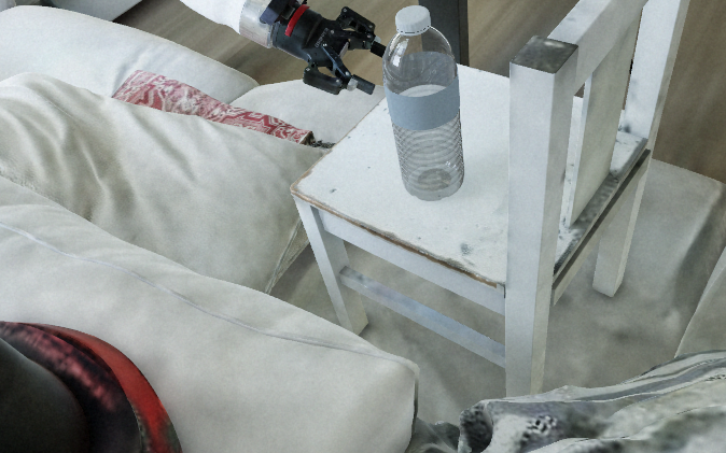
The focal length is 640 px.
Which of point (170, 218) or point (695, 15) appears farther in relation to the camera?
point (695, 15)

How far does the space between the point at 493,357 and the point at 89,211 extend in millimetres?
528

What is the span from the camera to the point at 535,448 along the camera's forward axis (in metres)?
0.389

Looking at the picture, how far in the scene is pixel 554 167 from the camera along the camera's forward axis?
428 millimetres

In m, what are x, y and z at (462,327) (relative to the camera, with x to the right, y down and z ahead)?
(0.110, 0.112, 0.707)

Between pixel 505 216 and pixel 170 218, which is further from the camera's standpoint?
pixel 170 218

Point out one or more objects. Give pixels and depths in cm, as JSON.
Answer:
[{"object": "grey patterned cloth", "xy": [617, 412], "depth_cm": 40.2}, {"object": "white chair", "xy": [526, 152], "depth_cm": 42.0}, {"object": "clear plastic bottle", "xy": [423, 72], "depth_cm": 52.7}]

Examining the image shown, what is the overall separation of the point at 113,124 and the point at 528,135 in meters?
0.714

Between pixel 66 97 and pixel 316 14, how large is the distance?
0.401 metres

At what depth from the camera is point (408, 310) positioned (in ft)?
2.420

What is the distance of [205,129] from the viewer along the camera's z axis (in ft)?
3.092

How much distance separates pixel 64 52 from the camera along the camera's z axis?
1.527 metres

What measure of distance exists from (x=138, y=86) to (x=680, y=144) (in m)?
1.244

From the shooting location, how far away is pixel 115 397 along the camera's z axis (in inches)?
15.96

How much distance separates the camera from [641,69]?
1.953 feet

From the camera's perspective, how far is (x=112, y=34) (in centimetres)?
153.7

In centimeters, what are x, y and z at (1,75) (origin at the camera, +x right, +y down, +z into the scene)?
(-89.8, -37.5, 158.2)

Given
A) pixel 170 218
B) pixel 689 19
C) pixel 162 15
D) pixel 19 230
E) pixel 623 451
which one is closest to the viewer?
pixel 623 451
